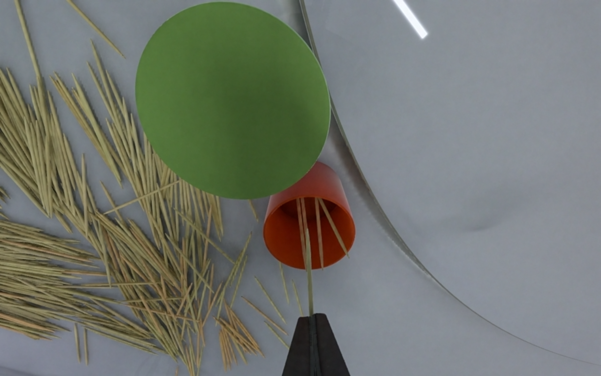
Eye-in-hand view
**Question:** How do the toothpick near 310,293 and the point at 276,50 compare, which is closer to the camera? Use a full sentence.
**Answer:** Of the toothpick near 310,293 and the point at 276,50, the one in front from the camera's view is the point at 276,50.

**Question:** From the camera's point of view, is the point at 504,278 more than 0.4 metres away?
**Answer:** No.

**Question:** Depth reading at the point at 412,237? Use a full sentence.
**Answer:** The point at 412,237 is at a depth of 0.15 metres.

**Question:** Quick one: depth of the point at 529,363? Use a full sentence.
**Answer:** From where the picture was taken, the point at 529,363 is about 0.26 metres away.

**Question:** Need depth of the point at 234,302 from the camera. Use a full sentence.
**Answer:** The depth of the point at 234,302 is 0.22 metres.

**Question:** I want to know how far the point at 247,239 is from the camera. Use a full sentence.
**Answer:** The point at 247,239 lies at roughly 0.19 metres from the camera.

